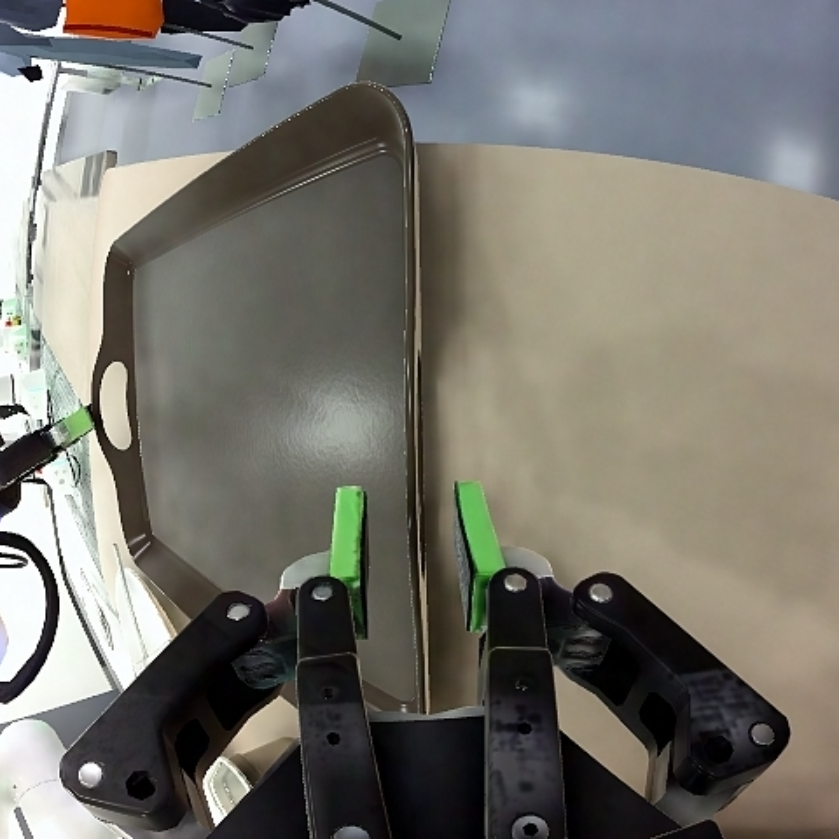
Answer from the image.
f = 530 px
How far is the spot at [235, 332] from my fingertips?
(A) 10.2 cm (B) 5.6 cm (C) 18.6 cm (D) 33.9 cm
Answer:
C
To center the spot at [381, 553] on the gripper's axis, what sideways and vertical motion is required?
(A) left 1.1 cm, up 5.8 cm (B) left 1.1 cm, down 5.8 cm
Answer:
B
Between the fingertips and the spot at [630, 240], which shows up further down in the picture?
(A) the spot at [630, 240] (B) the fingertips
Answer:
B
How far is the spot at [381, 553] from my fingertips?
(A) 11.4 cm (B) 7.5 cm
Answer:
B
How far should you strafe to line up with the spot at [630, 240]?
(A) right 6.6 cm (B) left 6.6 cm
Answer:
A
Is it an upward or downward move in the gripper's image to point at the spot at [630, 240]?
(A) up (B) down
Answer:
A
